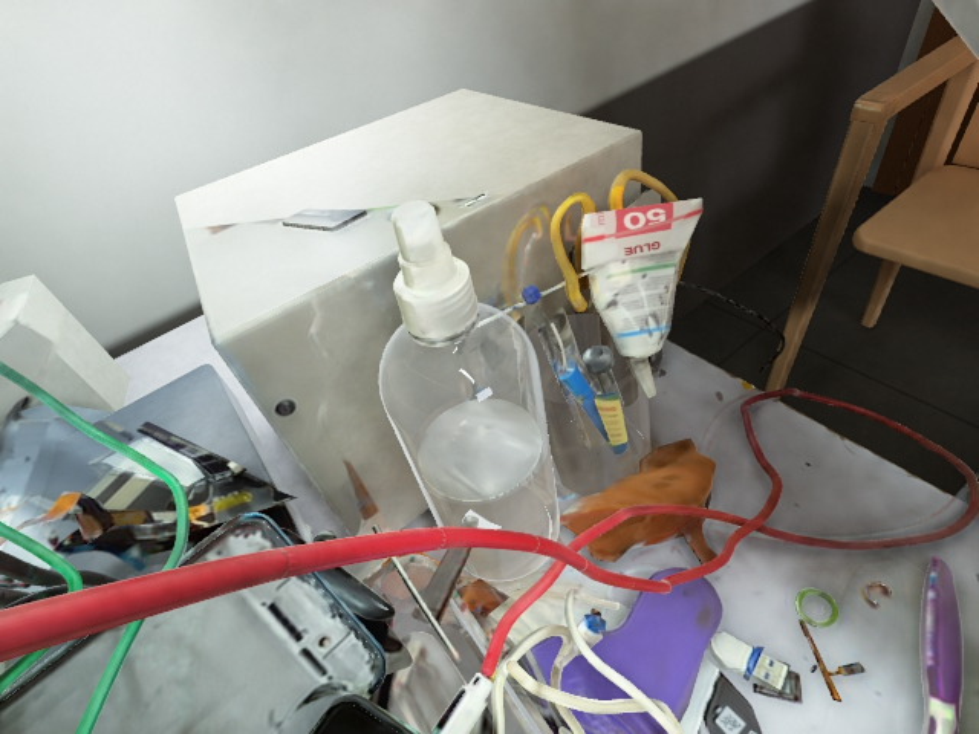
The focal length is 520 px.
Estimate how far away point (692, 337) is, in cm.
136.7
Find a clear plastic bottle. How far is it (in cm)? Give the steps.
Position in the image: (502, 456)
Opposite edges: (397, 438), (545, 418)
Size in pixels = √((545 - 397)² + (438 - 418)²) = 149 px
Actual size ≈ 6.2 cm
Depth = focal length · actual size / size in pixels = 520 · 6.2 / 149 = 21.6 cm
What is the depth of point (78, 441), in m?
0.365
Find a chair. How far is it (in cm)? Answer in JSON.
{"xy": [912, 228], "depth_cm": 85.8}
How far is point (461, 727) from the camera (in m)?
0.160
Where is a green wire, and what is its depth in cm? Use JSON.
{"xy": [60, 409], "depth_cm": 16.2}
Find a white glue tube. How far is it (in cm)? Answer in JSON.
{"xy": [638, 288], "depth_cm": 24.7}
